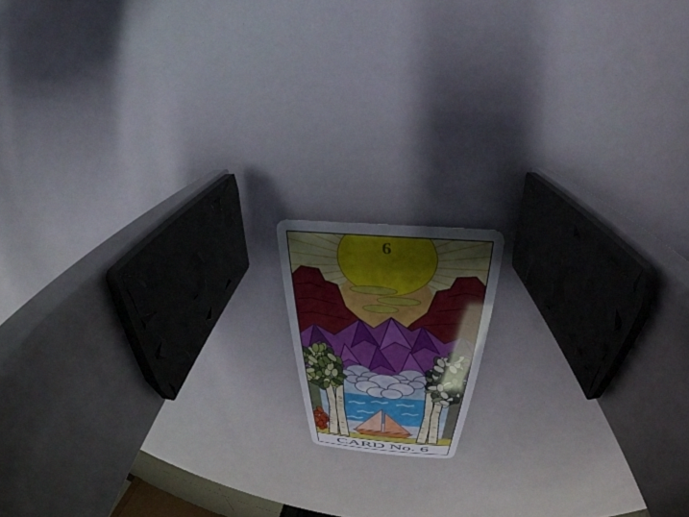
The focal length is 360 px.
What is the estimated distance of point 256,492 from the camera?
18.8 cm

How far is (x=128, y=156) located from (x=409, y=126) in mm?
86

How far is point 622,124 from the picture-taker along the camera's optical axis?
62mm

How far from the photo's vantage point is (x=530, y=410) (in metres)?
0.108

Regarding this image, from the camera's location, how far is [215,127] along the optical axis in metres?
0.085

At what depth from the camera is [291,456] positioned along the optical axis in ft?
0.500

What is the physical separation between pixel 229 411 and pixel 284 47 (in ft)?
0.469

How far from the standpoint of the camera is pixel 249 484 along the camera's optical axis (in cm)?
18.4

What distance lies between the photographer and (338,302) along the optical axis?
100 millimetres

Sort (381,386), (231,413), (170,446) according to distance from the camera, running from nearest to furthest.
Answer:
(381,386), (231,413), (170,446)

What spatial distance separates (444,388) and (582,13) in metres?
0.113

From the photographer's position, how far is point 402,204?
0.084 metres

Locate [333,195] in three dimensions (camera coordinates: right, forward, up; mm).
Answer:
(-3, 87, 16)

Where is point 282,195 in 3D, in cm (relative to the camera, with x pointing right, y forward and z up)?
(-1.6, 9.0, 1.6)

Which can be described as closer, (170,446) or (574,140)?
(574,140)

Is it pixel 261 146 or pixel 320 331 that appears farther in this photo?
pixel 320 331

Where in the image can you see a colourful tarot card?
(365, 341)

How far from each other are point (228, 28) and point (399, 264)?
0.075m
